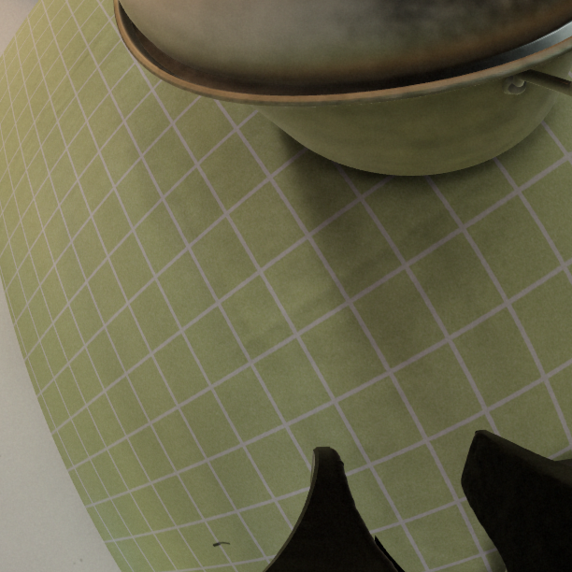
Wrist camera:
Measure point (172, 399) to the silver pot at (331, 129), straight line. Report lengths in mm. Tell me briefly.
=> Going straight from point (172, 399) to the silver pot at (331, 129) covers 231 mm.
Measure point (133, 417) to point (160, 278), straight line. Report lengths in mm. Tell me briefly.
=> Going straight from point (133, 417) to point (160, 278) covers 127 mm.
Measure point (217, 550) to point (519, 418), straight line. Report lengths in mm. Tell me briefly.
=> Going straight from point (217, 550) to point (519, 418) covers 259 mm.
Measure point (171, 109) to point (518, 503), straight line. Report lengths in mm. Tell me briefly.
=> Going straight from point (171, 109) to point (518, 503) covers 322 mm.
Say which is nearer to the lens: the silver pot at (331, 129) or point (518, 503). Tell me briefly.
=> Depth-wise, of the silver pot at (331, 129) and point (518, 503), the nearer is point (518, 503).
